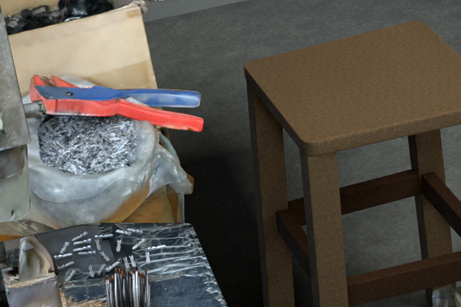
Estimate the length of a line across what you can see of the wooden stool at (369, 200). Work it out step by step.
Actual size ~ 31.4 cm
Edge pixels: (256, 210), (454, 194)
Size in the image = sqrt((454 - 256)**2 + (210 - 194)**2) = 199 px
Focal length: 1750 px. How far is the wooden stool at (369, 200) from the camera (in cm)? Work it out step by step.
Depth = focal length * actual size / size in the image = 1750 * 31.4 / 199 = 276.1 cm
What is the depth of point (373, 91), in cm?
257.0
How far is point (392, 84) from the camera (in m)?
2.580
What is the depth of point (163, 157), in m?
1.834
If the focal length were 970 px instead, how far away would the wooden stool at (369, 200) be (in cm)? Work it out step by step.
Depth = focal length * actual size / size in the image = 970 * 31.4 / 199 = 153.1 cm
